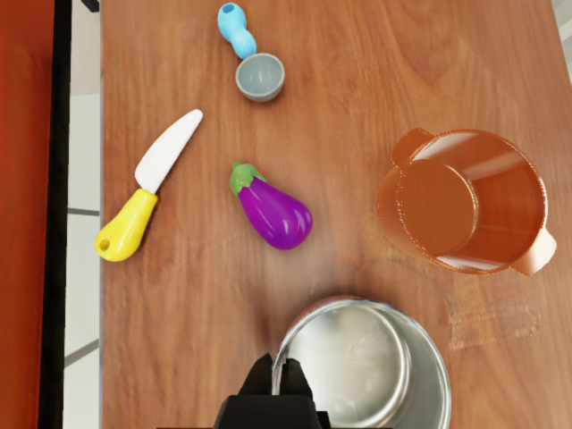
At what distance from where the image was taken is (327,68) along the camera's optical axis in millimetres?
165

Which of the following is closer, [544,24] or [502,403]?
[502,403]

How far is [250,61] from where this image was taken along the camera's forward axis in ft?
0.501

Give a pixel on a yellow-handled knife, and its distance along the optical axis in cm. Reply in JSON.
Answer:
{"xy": [107, 243], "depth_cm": 14.3}

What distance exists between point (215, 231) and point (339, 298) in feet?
0.333

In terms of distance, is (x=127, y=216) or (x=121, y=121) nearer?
(x=127, y=216)

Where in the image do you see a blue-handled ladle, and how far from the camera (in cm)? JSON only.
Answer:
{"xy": [260, 84], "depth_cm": 16.3}

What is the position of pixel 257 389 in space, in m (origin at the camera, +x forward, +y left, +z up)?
(0.094, 0.013, -0.083)

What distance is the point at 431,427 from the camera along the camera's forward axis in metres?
0.109

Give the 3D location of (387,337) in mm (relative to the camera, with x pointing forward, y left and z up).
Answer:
(136, -69, -84)

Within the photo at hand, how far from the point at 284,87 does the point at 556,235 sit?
0.239 meters

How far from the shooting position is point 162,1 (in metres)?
0.173

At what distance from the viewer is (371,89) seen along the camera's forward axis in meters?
0.163

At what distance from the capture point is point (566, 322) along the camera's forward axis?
5.70 inches

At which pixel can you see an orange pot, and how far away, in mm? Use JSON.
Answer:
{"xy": [454, 175], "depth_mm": 153}

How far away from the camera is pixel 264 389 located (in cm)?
9.4

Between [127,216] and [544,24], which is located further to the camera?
[544,24]

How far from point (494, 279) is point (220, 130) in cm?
24.0

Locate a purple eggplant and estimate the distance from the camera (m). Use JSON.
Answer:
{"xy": [286, 228], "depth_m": 0.131}

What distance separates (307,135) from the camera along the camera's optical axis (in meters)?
0.160

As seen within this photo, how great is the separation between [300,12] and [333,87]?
7.3 cm
